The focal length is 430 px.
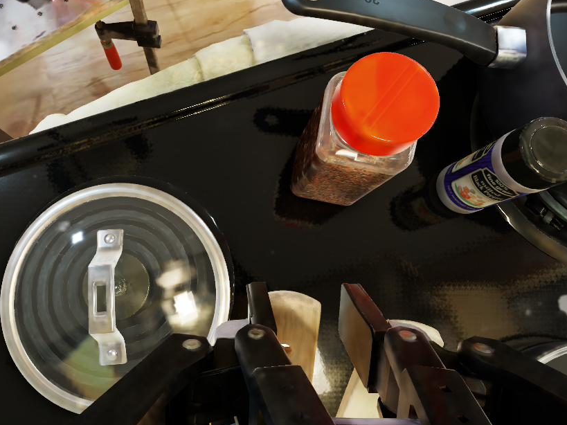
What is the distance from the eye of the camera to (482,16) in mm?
435

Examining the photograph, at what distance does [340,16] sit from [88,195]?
0.230 m

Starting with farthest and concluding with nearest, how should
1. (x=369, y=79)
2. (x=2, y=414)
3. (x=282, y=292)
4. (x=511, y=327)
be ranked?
(x=511, y=327)
(x=2, y=414)
(x=369, y=79)
(x=282, y=292)

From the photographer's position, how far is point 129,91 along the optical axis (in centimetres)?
43.1

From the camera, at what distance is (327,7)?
28.6 cm

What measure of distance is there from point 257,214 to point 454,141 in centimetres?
19.3

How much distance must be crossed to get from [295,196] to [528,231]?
0.202 metres

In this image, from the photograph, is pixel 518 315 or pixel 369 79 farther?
pixel 518 315

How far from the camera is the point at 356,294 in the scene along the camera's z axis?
161 mm

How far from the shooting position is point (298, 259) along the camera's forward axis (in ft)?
1.204

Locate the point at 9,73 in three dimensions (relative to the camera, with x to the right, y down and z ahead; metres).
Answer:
(-0.873, -0.445, 1.247)

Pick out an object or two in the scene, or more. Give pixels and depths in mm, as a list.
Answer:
- small spice bottle (478, 192): 348 mm

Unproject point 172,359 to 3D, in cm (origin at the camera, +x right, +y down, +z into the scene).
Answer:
(-2.8, 3.7, 10.7)

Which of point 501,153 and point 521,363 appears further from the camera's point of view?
point 501,153

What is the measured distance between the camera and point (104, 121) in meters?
0.357

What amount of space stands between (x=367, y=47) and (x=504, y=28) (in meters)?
0.112

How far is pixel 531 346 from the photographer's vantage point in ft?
1.261

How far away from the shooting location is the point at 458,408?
94 mm
